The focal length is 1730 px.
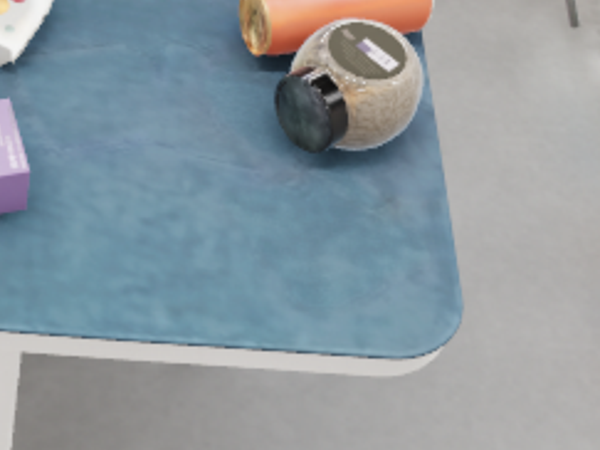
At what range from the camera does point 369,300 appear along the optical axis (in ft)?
3.920

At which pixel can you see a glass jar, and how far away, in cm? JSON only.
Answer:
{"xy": [359, 65], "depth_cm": 125.2}

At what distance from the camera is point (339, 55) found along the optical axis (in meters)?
1.254

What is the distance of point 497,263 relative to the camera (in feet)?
7.342

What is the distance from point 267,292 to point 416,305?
0.104 meters

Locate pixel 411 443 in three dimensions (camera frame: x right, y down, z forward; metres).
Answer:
(0.129, 0.254, 2.018)

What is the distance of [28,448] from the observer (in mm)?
1913

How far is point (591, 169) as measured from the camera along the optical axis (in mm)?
2390

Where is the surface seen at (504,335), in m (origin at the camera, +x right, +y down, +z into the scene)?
(0.254, 0.136, 2.158)

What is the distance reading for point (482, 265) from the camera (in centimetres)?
223.0

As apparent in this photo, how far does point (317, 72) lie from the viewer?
1244 millimetres

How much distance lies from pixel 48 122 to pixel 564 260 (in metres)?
1.146

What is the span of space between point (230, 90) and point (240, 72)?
2.2cm

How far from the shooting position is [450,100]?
2432 mm

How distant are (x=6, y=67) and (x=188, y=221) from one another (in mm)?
193
